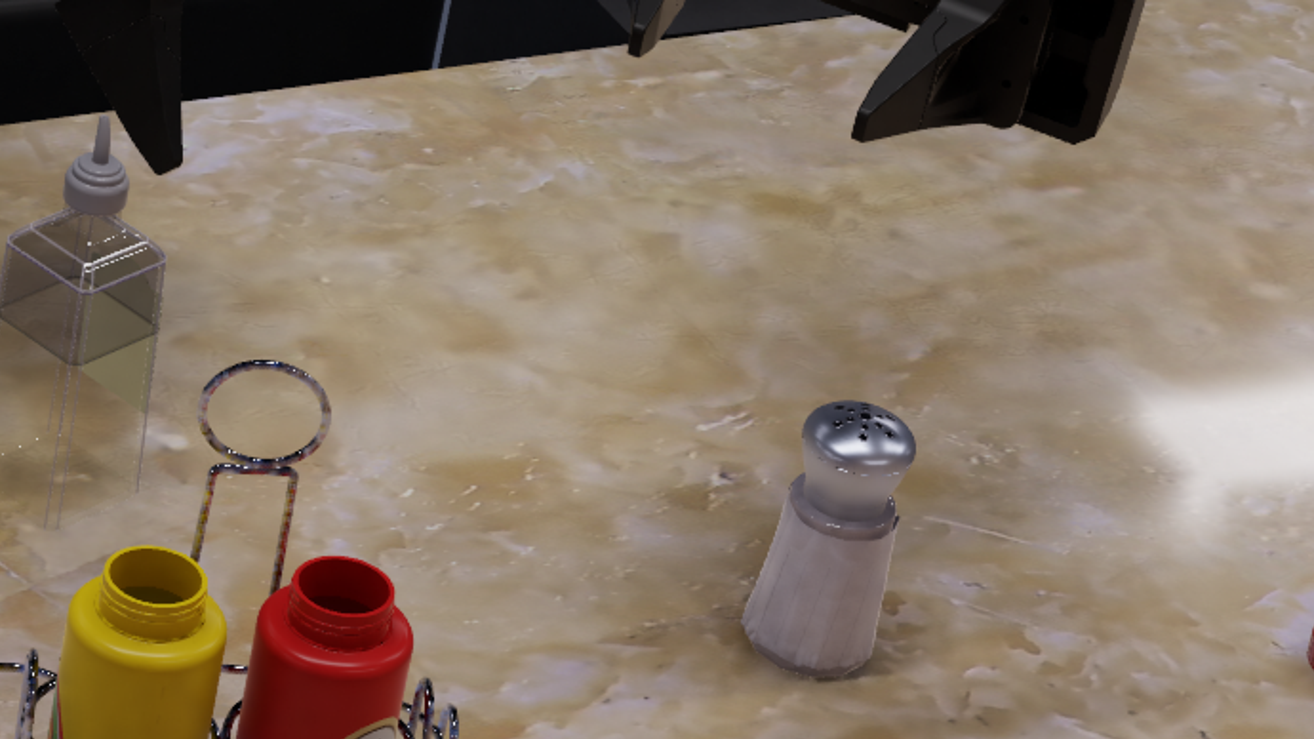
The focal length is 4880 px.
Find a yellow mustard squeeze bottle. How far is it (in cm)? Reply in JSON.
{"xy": [168, 644], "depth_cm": 140.0}
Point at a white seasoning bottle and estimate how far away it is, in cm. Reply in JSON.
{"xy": [785, 621], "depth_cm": 163.7}
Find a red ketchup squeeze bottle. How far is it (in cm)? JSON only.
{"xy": [334, 629], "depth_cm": 140.8}
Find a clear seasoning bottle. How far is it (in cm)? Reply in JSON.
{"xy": [71, 292], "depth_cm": 158.8}
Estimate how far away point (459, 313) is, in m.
1.794
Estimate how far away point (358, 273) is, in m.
1.804
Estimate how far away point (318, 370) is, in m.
1.746
